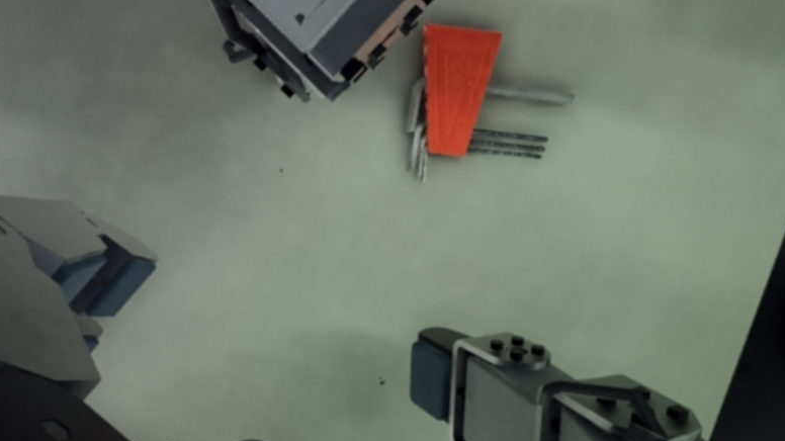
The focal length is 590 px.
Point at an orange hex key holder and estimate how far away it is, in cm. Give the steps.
Position in the image: (455, 84)
Edge pixels: (447, 154), (462, 28)
Span in the image = √((462 − 447)² + (154 − 28)²) = 127 px
Real span ≈ 5.0 cm
Distance from the camera = focal length × real span ÷ span in the image = 590 × 5.0 ÷ 127 = 23.2 cm
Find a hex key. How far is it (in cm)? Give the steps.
Position in the image: (569, 98)
Edge pixels: (486, 88), (574, 99)
Span in the image = √((574 − 486)² + (99 − 88)²) = 89 px
Real span ≈ 3.6 cm
Distance from the camera = focal length × real span ÷ span in the image = 590 × 3.6 ÷ 89 = 23.9 cm
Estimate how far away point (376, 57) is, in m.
0.104
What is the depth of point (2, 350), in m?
0.078
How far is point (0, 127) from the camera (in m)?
0.241
